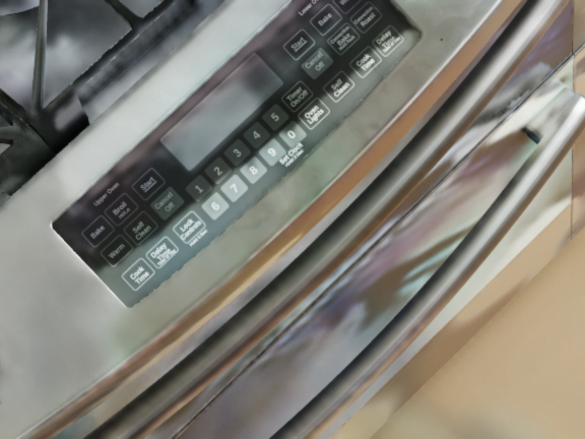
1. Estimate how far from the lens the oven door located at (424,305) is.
~2.31 metres.
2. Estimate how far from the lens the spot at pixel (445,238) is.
~2.42 metres.
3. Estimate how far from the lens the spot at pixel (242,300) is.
~2.13 metres.
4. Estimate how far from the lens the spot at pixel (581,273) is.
~2.79 metres.
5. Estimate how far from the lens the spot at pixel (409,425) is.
~2.74 metres.
